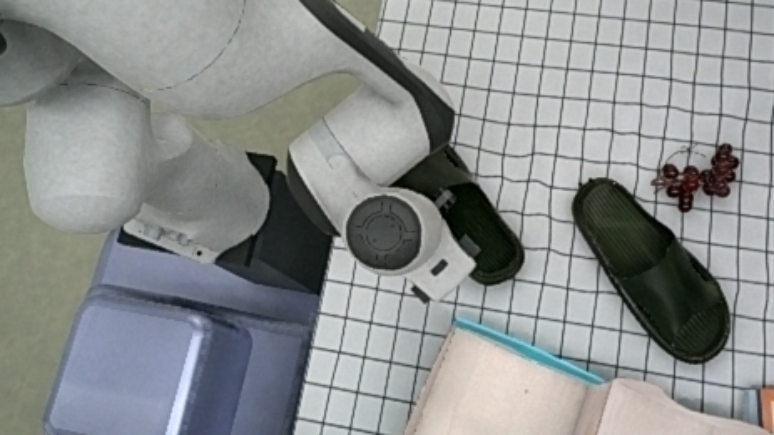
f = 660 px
Edge to edge, the dark green slipper @ (599, 204) spans 4.3 inches.
The real-world length of the dark green slipper @ (599, 204) comes to approximately 11.0 inches.
